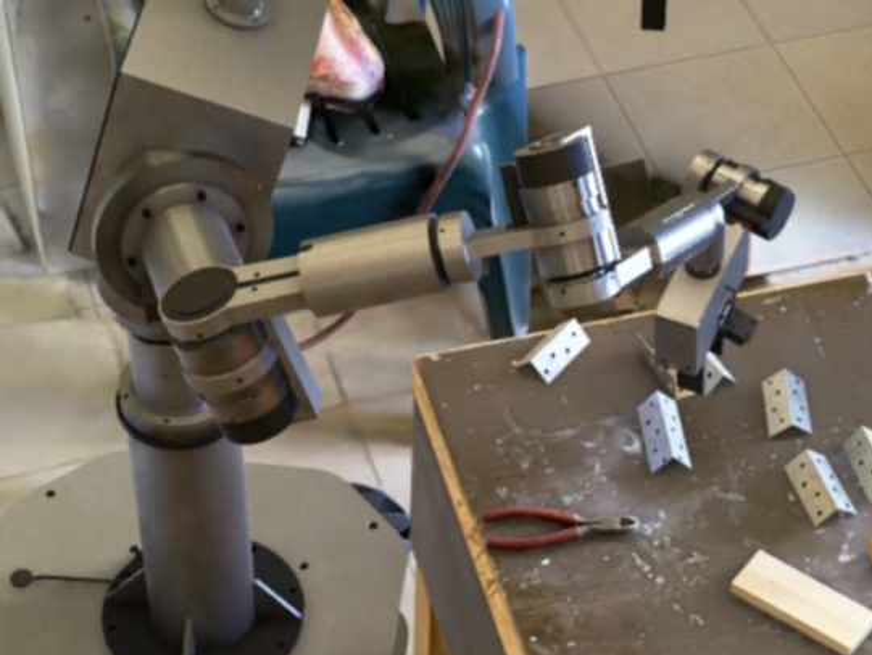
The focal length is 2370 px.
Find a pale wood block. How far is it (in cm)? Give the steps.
Location: (816, 621)
Edge pixels: (742, 569), (865, 637)
Size in pixels = sqrt((865 - 742)^2 + (637 - 569)^2) = 141 px
Physical size: about 13.6 cm
Distance from the camera = focal length * physical size / size in pixels = 2370 * 13.6 / 141 = 228.6 cm
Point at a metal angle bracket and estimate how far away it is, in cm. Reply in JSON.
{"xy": [561, 337], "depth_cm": 251.7}
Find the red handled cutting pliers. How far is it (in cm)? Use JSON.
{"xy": [564, 536], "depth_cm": 233.0}
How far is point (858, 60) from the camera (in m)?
4.29
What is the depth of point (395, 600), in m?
2.97
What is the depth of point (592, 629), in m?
2.26
